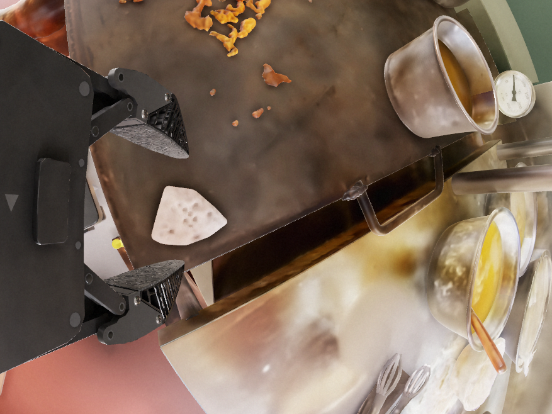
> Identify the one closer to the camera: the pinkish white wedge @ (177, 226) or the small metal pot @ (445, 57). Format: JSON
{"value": "pinkish white wedge"}
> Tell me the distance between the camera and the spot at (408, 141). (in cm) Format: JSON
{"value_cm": 34.0}
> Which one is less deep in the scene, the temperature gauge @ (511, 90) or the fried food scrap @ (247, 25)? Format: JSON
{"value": "fried food scrap"}
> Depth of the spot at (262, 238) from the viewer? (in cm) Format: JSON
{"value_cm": 32.2}
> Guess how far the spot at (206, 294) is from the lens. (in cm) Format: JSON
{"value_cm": 90.6}
